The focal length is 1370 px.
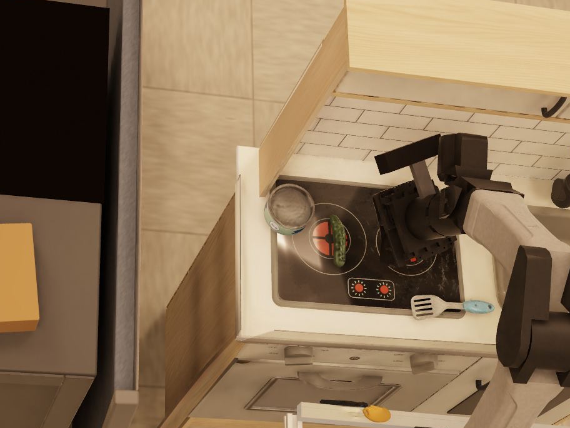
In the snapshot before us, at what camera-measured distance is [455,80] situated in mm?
1540

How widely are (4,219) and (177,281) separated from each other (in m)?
0.934

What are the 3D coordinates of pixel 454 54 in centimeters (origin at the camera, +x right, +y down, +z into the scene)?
(19.2, -18.1, 155.2)

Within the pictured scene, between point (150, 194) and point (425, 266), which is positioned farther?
point (150, 194)

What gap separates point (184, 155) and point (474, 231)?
3.865 feet

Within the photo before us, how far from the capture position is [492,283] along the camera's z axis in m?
1.952

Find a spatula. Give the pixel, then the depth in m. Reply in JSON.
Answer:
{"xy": [439, 305], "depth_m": 1.892}

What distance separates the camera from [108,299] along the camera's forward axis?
1767 millimetres

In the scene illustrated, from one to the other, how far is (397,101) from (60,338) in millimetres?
496

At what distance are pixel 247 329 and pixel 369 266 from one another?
204 mm

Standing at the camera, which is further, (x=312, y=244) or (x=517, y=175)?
(x=517, y=175)

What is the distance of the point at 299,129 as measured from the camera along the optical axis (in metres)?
1.730

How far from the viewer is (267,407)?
2157mm

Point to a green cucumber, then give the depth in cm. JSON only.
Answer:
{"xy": [339, 231], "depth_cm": 189.0}

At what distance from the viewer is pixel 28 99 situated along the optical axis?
1712 mm

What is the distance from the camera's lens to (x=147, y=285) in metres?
2.538

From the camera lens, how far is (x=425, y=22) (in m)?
1.558

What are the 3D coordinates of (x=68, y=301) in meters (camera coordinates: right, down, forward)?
(-0.257, 0.103, 1.624)

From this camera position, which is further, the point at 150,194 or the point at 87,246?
the point at 150,194
